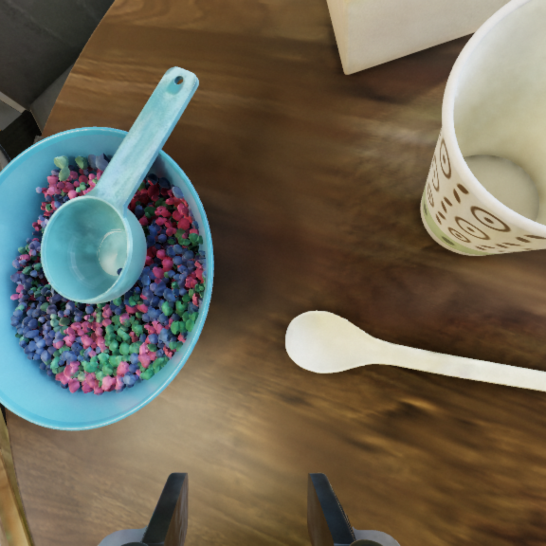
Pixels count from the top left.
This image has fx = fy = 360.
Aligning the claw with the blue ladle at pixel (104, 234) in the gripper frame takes 9.1 cm to the left and 10.9 cm up.
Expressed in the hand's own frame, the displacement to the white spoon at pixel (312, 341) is 4.2 cm to the right, 4.1 cm up and 9.4 cm forward.
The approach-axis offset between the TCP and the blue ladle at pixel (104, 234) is 9.8 cm.
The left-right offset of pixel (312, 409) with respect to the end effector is 4.2 cm to the right.
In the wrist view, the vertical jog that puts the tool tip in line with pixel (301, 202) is 13.2 cm up.
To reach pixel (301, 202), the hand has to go right.
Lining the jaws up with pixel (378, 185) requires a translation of 8.5 cm to the right and 14.0 cm up.
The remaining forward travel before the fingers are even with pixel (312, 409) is 9.3 cm.
